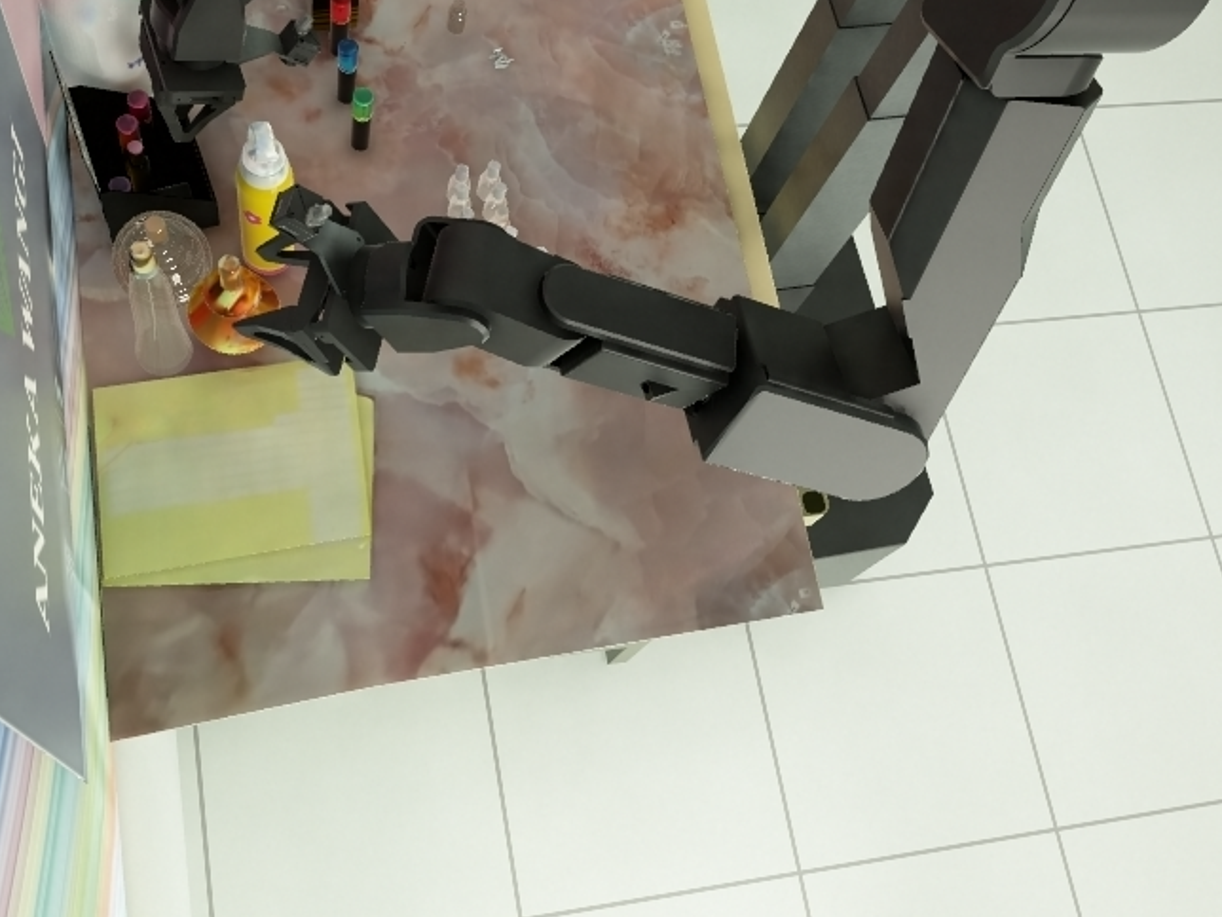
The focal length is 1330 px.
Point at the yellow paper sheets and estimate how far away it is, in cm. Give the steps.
Pixel: (203, 483)
Opposite edges: (99, 483), (362, 447)
Size in pixels = sqrt((362 - 99)^2 + (483 - 447)^2) = 265 px
Real size: about 22.9 cm
Depth = focal length * real size / size in pixels = 1330 * 22.9 / 265 = 114.9 cm
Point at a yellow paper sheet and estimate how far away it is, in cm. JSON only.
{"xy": [295, 559], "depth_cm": 115.6}
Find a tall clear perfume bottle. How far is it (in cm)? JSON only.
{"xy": [167, 340], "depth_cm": 114.1}
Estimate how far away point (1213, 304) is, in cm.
227.9
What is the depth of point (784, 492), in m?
1.250
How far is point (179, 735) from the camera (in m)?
1.793
